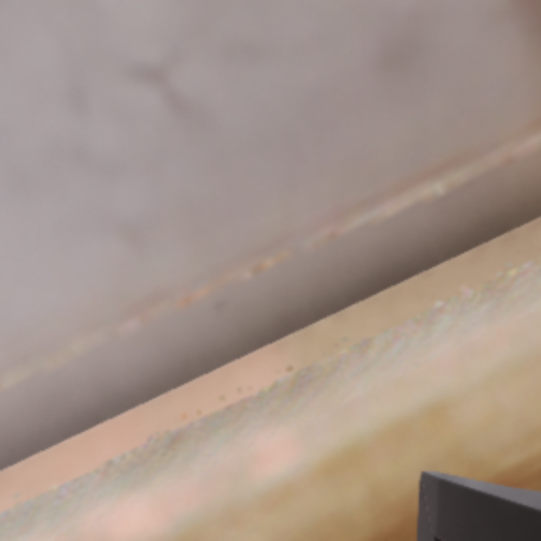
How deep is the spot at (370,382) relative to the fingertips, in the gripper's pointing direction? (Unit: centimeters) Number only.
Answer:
9.4
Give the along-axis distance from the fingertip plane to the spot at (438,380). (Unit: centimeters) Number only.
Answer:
9.2
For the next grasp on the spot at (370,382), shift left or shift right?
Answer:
right
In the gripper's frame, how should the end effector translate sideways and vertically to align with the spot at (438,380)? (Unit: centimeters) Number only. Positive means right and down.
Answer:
+5.9, +1.2
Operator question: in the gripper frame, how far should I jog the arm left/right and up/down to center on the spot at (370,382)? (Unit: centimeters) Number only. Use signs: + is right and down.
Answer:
+4.3, +1.3
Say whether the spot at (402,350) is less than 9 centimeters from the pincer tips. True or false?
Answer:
False.
